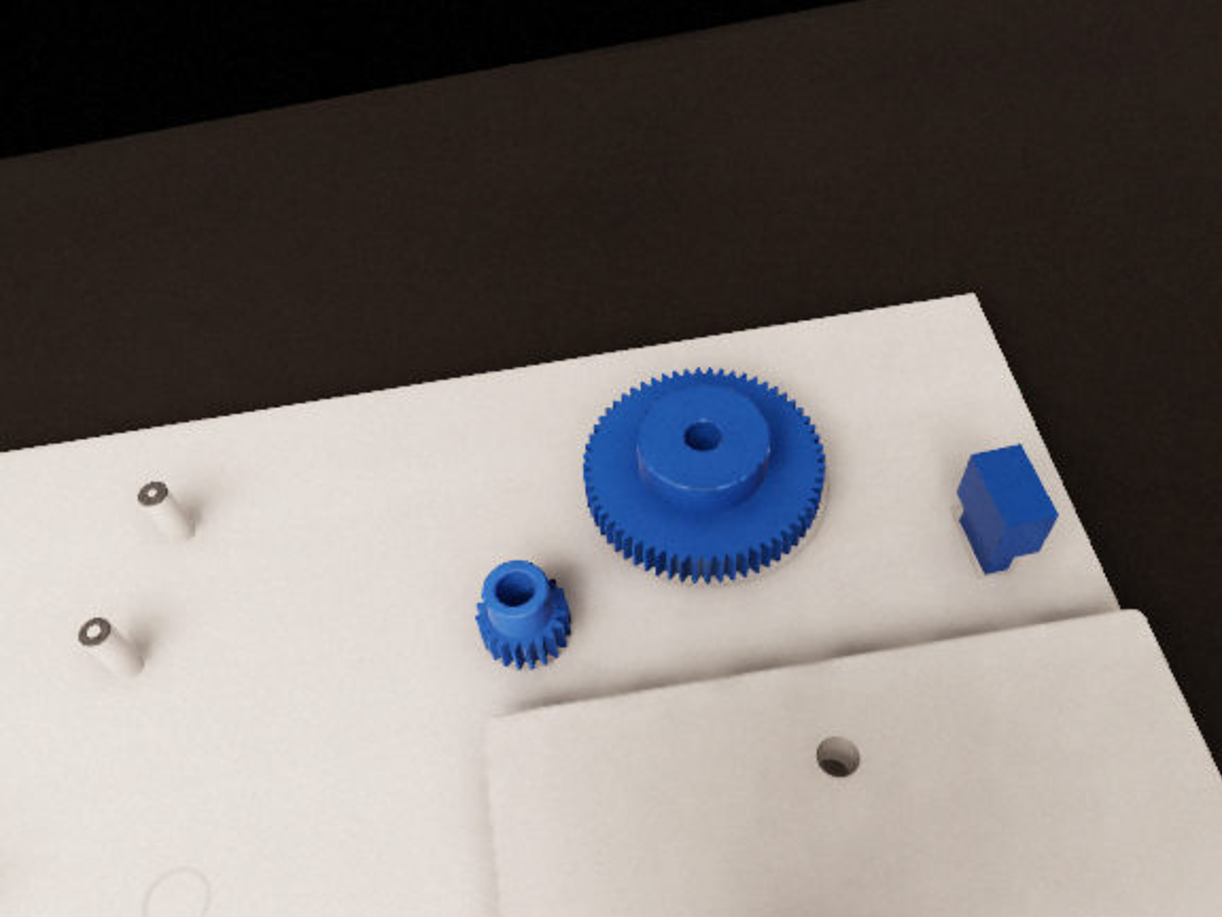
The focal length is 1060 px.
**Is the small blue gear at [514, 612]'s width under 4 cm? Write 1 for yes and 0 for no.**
1

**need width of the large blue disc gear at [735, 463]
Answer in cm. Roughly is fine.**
~6 cm

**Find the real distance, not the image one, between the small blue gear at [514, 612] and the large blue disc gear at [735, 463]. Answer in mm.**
~66 mm

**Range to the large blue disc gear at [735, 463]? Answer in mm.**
~258 mm

